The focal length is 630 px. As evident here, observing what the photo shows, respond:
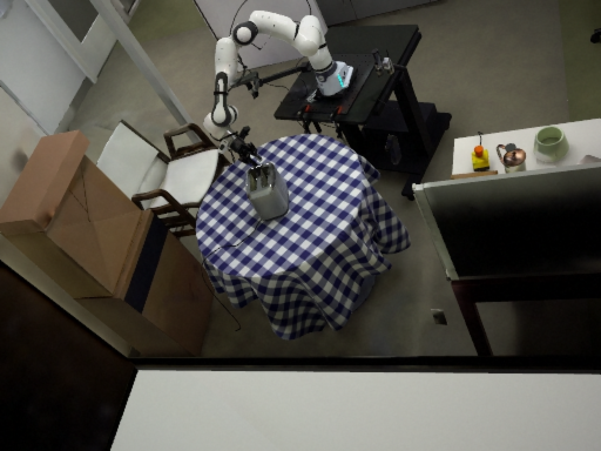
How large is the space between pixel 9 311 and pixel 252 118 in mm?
2485

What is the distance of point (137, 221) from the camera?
133.80 inches

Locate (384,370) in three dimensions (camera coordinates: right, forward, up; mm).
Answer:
(430, 3204, -742)

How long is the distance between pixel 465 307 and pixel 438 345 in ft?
1.961

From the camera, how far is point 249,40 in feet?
9.726

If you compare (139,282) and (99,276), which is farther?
(139,282)

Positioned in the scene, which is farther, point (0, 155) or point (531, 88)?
point (531, 88)

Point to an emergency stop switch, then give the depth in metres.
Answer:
[479, 154], 2.704 metres

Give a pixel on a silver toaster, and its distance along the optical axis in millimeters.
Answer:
[258,189], 2941 millimeters

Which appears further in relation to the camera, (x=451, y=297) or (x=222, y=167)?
(x=222, y=167)

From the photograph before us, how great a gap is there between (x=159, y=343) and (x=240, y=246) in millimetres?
920

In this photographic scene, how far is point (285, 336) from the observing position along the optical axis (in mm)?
3116

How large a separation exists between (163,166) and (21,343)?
4.749ft

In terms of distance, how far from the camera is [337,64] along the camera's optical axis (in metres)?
3.261

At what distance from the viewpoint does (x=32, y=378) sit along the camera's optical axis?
10.264 feet

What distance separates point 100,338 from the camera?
11.774 ft

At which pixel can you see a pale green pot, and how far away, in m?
[547,140], 2.698 m

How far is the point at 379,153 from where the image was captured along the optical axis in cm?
395.7

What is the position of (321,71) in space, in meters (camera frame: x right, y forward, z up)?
(0.105, 3.185, 0.786)

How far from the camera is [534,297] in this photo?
8.071 ft

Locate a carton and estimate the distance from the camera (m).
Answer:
(40, 202), 2.748 m
